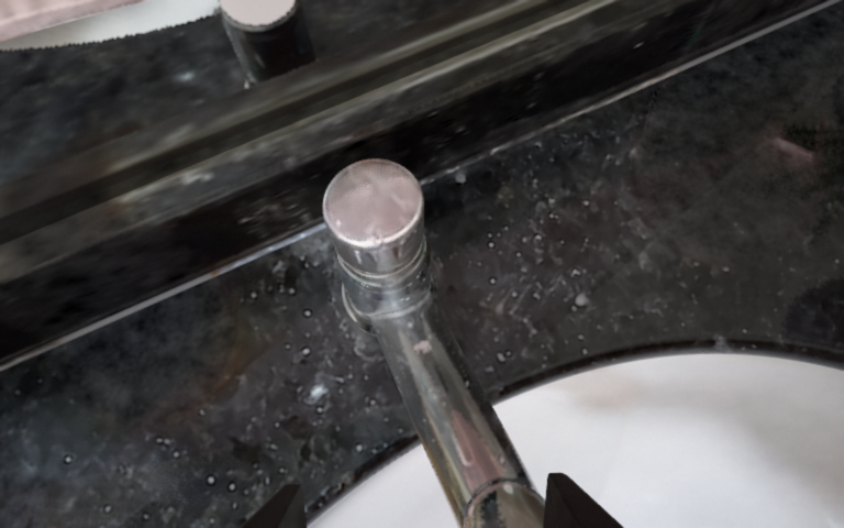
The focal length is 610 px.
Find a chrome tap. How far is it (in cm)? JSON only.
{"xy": [364, 201], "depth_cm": 18.4}
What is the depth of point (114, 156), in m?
0.204
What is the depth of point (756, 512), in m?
0.336
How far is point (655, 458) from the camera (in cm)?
34.1
